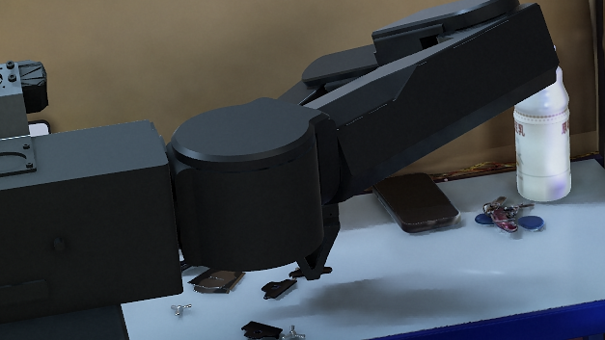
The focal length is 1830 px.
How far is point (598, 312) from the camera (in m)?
2.02
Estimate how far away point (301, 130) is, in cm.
151.9
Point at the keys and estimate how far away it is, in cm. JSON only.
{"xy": [506, 223], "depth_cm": 220.7}
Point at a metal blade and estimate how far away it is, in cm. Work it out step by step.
Pixel: (222, 275)
Edge pixels: (193, 278), (235, 278)
Span in the image = 235 − 193 = 42 px
Physical span ≈ 5.0 cm
Distance = focal length × physical span ÷ span in the image = 1830 × 5.0 ÷ 42 = 217.9 cm
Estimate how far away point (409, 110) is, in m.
1.64
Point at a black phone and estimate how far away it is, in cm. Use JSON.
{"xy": [413, 192], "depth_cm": 230.7}
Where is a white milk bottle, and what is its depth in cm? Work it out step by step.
Pixel: (539, 124)
Edge pixels: (515, 134), (569, 133)
Span in the image = √((569 − 515)² + (134 − 133)²) = 54 px
Physical span ≈ 6.6 cm
Distance = focal length × physical span ÷ span in the image = 1830 × 6.6 ÷ 54 = 223.7 cm
